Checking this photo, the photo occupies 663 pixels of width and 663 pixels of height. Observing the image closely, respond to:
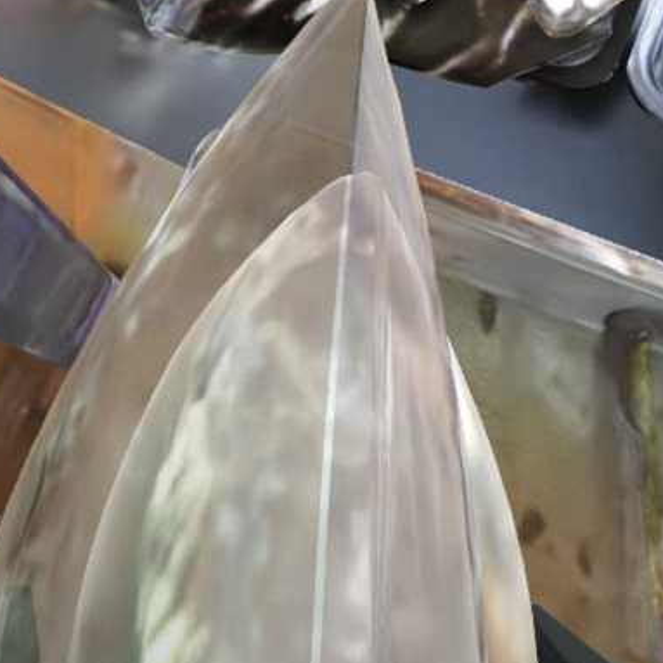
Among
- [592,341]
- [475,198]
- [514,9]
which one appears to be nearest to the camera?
[475,198]

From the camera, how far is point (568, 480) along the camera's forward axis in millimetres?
374

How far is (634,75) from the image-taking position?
0.475 metres

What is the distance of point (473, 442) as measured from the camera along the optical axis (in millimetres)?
71

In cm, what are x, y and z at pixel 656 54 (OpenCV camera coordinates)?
(22.1, -18.8, 52.3)

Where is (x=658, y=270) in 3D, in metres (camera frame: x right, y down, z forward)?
(0.144, -0.027, 0.338)

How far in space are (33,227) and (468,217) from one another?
191 millimetres

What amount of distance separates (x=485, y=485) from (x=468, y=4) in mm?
433

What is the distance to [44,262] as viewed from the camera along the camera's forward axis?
0.819 feet

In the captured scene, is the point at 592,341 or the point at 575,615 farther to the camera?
the point at 592,341

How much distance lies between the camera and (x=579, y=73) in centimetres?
47.2

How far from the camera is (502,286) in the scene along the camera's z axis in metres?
0.385

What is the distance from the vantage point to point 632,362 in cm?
38.6

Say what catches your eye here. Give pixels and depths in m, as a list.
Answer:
- translucent whitish pouch (326, 456): 0.062 m

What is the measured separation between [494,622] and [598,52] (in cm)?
48.0

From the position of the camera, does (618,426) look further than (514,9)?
No

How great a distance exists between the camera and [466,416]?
7.1 cm

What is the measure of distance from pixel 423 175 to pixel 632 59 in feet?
0.731
